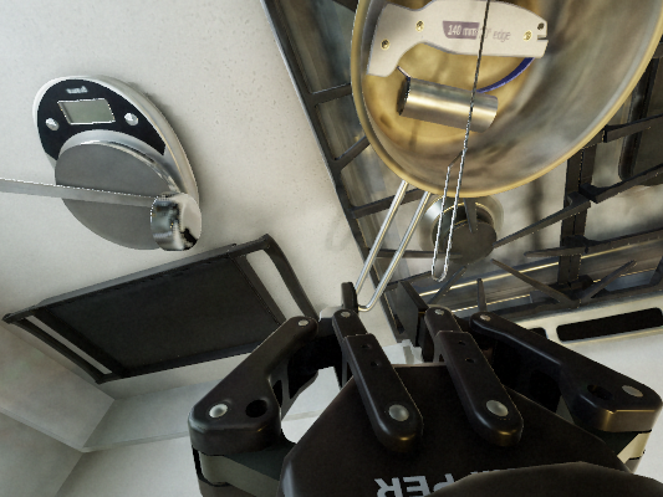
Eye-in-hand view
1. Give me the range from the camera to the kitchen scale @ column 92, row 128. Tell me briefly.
Its depth is about 32.1 cm.
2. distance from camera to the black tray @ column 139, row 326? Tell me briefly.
Roughly 52.6 cm from the viewpoint.
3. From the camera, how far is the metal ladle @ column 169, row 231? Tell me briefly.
Around 29.3 cm.
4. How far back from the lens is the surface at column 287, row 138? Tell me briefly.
33.6 cm from the camera.
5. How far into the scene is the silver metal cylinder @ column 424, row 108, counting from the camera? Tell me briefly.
Around 23.8 cm.
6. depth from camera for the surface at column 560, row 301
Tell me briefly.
Looks like 39.8 cm.
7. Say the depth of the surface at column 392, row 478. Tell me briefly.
Around 6.0 cm.
